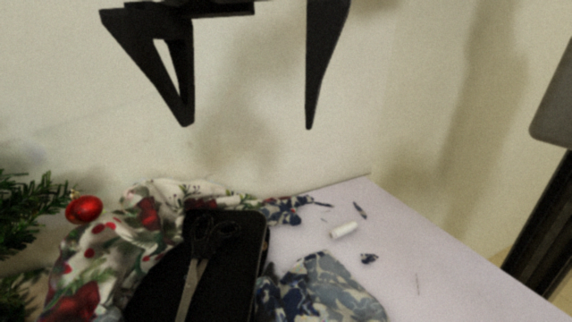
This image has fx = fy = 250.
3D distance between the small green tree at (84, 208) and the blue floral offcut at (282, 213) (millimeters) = 308
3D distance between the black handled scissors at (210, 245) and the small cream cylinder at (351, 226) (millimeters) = 242
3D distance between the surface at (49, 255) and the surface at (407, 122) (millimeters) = 744
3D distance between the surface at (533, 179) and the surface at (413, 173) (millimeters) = 907
